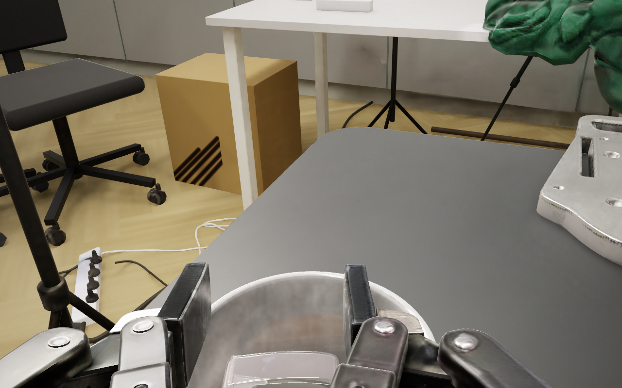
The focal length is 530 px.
Q1. Homework: in the wrist camera image, how far above or below the gripper axis is the surface at column 512, row 309? Use mm.
A1. down: 103

Q2. What horizontal-and-vertical displacement aligns the gripper with the surface at column 504, row 290? Use mm.
A2. right: 153 and down: 99

Q3. how far do I still have to push forward to be even with the surface at column 504, row 290
Use mm. Leave out the unit.
A3. 186

Q4. Please report the left/right offset of the surface at column 512, row 309 from the gripper. Use mm.
A4. right: 152

